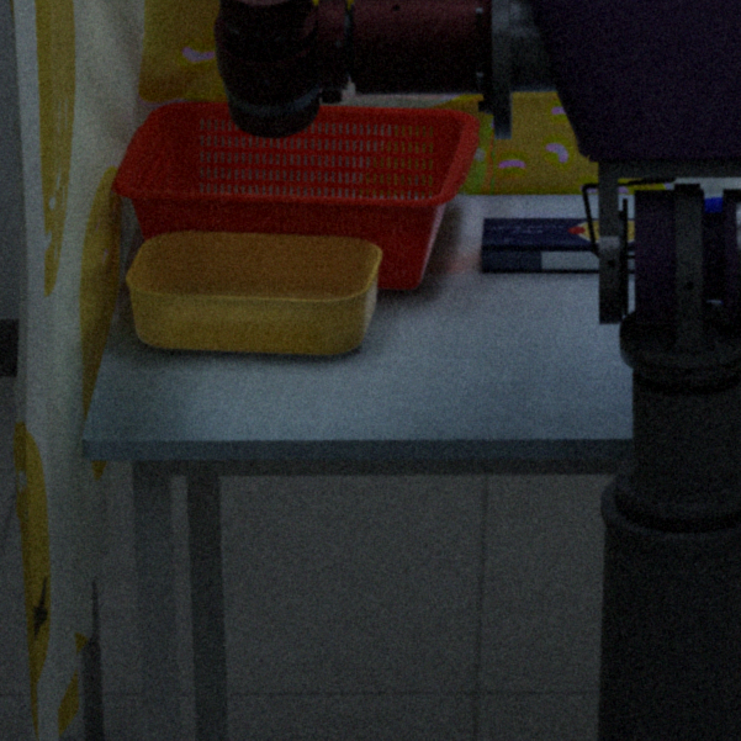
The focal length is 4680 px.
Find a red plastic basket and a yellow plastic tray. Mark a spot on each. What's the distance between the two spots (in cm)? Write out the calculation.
Red plastic basket: pixel (154, 167), depth: about 483.1 cm
Yellow plastic tray: pixel (254, 302), depth: about 455.9 cm
Difference in the image plane: about 17.8 cm
Depth difference = 483.1 - 455.9 = 27.2 cm
Total distance = sqrt(difference in the image plane^2 + depth difference^2) = sqrt(17.8^2 + 27.2^2) = 32.5 cm
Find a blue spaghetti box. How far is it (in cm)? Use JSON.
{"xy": [562, 244], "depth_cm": 476.3}
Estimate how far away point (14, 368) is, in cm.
630.1
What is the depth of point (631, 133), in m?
4.133
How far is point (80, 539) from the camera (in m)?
4.604
